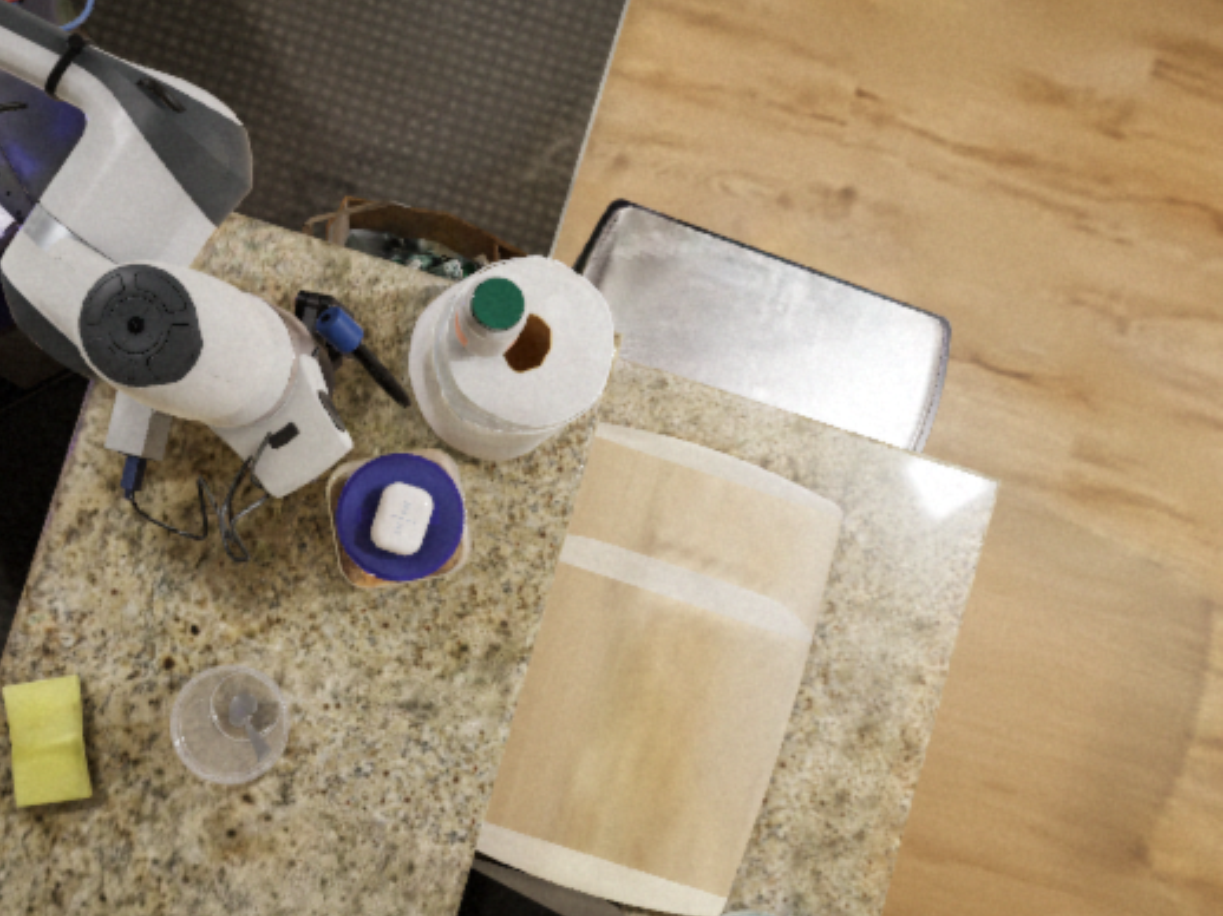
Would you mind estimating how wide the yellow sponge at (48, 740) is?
My estimate is 0.07 m.
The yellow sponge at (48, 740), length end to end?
Maybe 0.12 m.
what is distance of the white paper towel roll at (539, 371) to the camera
1.14 m from the camera.
